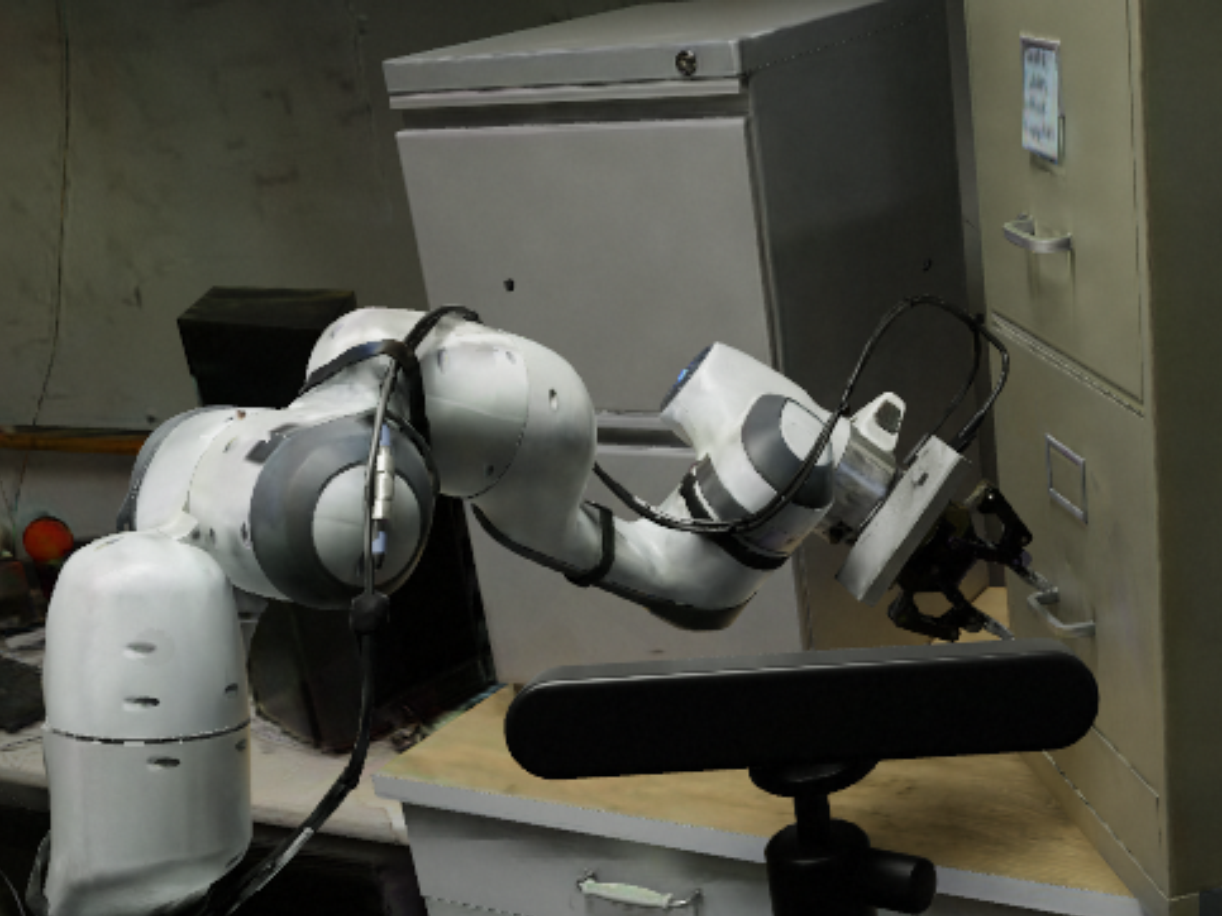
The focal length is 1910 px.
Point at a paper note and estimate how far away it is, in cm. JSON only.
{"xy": [1043, 107], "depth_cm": 143.5}
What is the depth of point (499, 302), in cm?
185.3
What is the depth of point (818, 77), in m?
1.785
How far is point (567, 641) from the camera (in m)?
1.992
